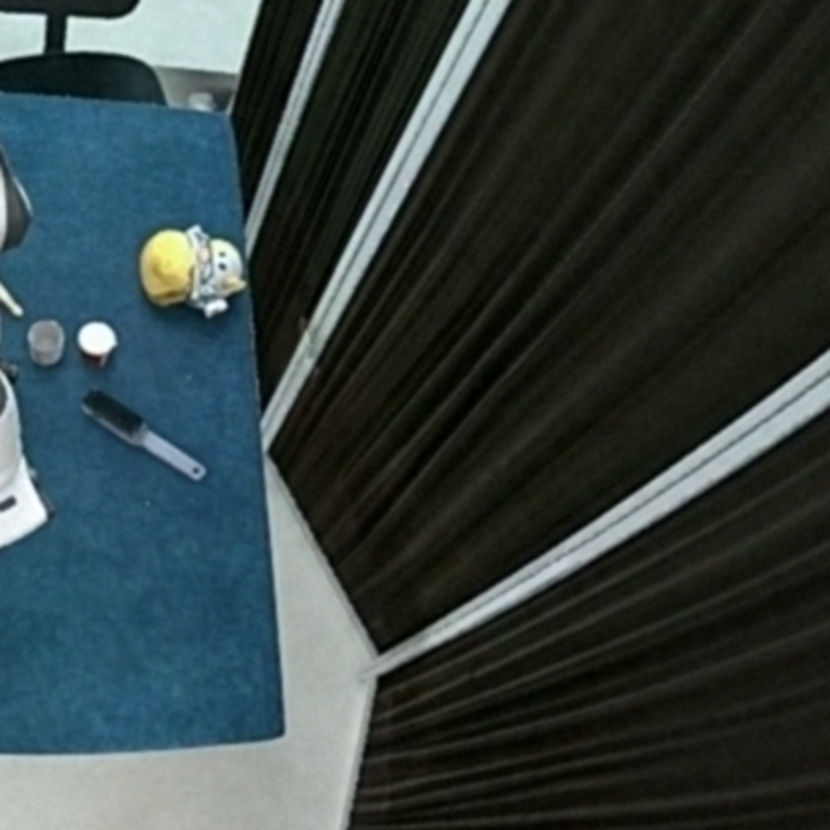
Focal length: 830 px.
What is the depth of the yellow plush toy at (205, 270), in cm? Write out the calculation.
Physical span ≈ 16.1 cm
Edges: (142, 282), (241, 264)
Span in the image = √((241 - 142)² + (282 - 264)²) = 101 px
Depth = focal length · physical span / span in the image = 830 · 16.1 / 101 = 132.3 cm
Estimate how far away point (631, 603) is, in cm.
92.7
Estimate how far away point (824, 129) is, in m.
0.639
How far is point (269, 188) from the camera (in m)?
2.005
